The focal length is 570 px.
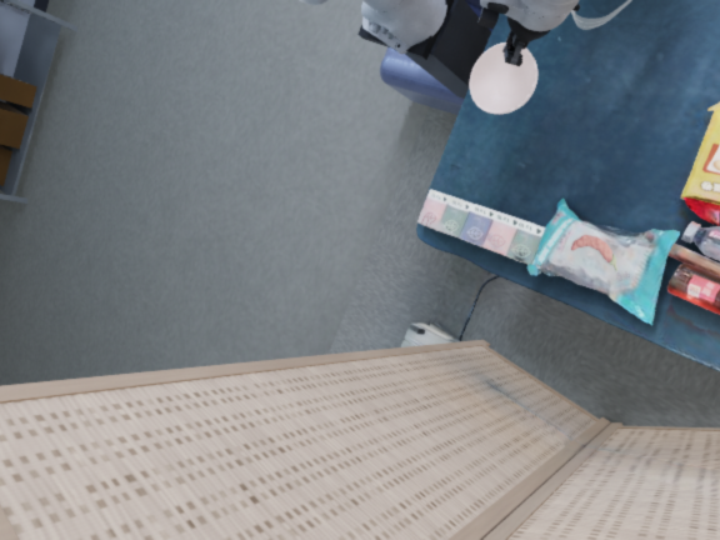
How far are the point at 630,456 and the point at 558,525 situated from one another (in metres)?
0.537

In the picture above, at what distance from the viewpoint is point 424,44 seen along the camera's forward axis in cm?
130.2

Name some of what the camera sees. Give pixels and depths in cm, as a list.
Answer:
- white bowl (511, 90): 103.8 cm
- long rectangular box (489, 234): 116.7 cm

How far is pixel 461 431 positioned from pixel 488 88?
692mm

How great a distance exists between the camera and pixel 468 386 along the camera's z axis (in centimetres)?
148.2

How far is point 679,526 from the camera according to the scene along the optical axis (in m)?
0.864

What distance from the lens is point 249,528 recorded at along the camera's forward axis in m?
0.653

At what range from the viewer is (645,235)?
1.018m

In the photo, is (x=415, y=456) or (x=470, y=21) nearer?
(x=415, y=456)

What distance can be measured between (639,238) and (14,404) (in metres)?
1.000

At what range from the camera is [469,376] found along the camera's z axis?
156.5cm

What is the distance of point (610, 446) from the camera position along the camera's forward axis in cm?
145.4

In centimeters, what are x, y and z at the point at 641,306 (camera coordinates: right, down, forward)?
(50.0, 6.6, 101.7)

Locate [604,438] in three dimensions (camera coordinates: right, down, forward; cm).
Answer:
(66.4, 45.7, 155.5)

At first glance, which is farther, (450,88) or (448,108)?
(448,108)

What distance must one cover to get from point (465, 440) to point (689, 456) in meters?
0.551

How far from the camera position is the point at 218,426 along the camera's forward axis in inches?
31.79

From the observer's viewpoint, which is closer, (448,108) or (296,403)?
(296,403)
